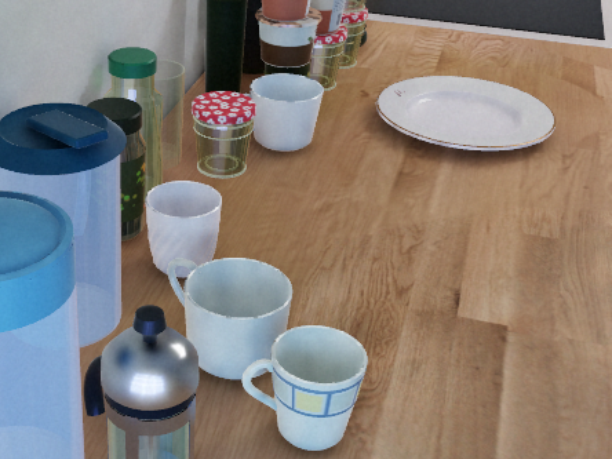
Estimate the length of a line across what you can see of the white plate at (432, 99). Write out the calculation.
True size ≈ 24.6 cm
Edges: (376, 101), (555, 124)
Size in pixels = √((555 - 376)² + (124 - 101)²) = 180 px
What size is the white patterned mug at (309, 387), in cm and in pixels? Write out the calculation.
True size ≈ 9.7 cm
Edges: (277, 421), (356, 339)
Size in pixels = √((356 - 277)² + (421 - 339)²) = 114 px
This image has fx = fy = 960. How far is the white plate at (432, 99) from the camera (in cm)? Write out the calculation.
Distance from the camera = focal length × true size / size in pixels = 960 × 24.6 / 180 = 131.2 cm
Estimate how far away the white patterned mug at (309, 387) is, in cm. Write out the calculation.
Distance from the camera = focal length × true size / size in pixels = 960 × 9.7 / 114 = 81.7 cm
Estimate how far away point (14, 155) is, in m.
0.822
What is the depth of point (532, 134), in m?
1.303
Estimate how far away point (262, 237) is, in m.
1.105
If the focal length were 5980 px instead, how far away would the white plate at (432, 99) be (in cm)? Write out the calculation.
Distance from the camera = focal length × true size / size in pixels = 5980 × 24.6 / 180 = 817.3 cm
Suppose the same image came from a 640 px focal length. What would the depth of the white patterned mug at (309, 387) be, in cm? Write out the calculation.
Distance from the camera = focal length × true size / size in pixels = 640 × 9.7 / 114 = 54.5 cm
